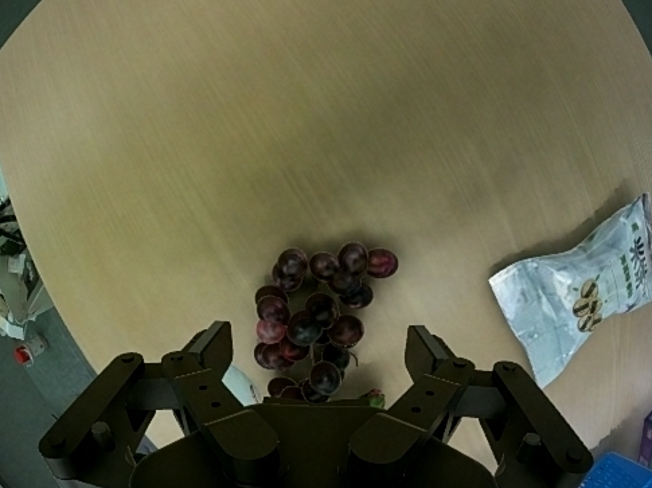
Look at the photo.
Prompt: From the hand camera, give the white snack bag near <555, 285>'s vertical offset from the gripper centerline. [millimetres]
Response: 13 millimetres up.

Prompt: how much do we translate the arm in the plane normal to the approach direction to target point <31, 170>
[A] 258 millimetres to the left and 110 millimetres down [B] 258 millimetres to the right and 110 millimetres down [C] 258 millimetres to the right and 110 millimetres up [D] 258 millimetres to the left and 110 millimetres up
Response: D

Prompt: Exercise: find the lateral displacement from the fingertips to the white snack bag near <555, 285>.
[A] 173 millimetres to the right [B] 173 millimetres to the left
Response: A

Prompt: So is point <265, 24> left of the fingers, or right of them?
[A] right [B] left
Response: B

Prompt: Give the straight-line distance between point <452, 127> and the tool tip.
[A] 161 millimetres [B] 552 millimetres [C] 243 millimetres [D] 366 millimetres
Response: A

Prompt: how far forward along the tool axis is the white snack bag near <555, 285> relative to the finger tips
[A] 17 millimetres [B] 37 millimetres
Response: B

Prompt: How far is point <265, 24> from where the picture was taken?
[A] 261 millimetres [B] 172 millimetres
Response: B

